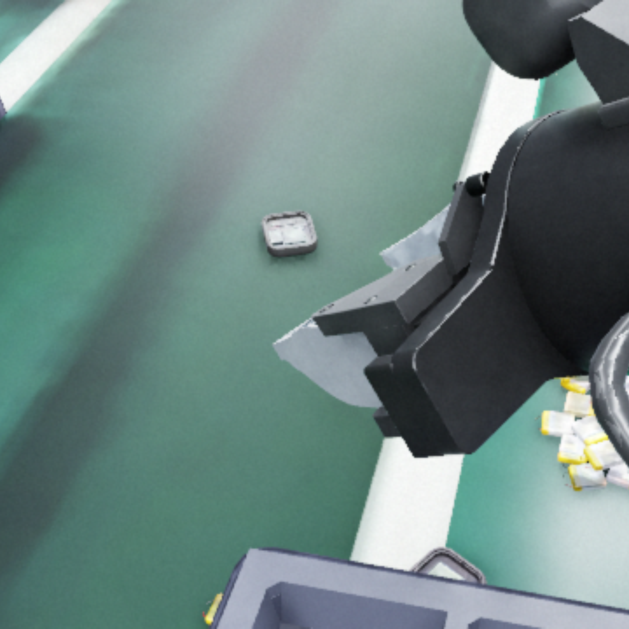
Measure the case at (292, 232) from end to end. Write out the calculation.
True span ≈ 3.7 cm
Edges: (263, 237), (315, 230)
Span in the image = √((315 − 263)² + (237 − 230)²) = 52 px
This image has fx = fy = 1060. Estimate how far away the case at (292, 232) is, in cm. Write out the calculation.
Depth = focal length × true span / span in the image = 1060 × 3.7 / 52 = 75.4 cm
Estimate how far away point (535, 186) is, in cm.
23.6
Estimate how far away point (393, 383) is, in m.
0.221
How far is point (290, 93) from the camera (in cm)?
91.7
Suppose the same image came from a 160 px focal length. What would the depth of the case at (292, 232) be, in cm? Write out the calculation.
Depth = focal length × true span / span in the image = 160 × 3.7 / 52 = 11.4 cm
